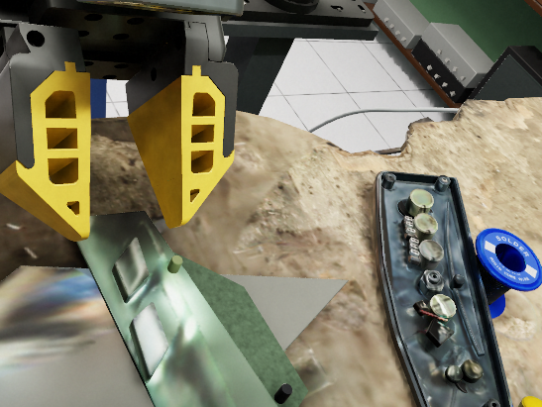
From where this photo was taken, how far away is the point at x=137, y=207 (centimeters)? Round it. Write numbers in words.
Thirty-three centimetres.
From where this photo was taken, how far away is the dark elongated panel at x=425, y=269 (centimeters)? Round it. Write numbers in words.
Thirty-seven centimetres.
From where this photo was taken, how far away is the blue solder spool at x=506, y=258 (centimeters)? Round it. Write numbers in words.
Thirty-eight centimetres.
From where this photo was taken, how far away is the green board at x=235, y=394 (centimeters)? Round it. Write numbers in words.
Twenty-seven centimetres.
From where this photo was taken, how far away is the point at x=76, y=122 (centimeters)? Round it. Write numbers in words.
Twenty-two centimetres.
From where this photo was taken, how far away is the point at x=440, y=403 (centimeters)? Round it. Write numbers in words.
Thirty-one centimetres.
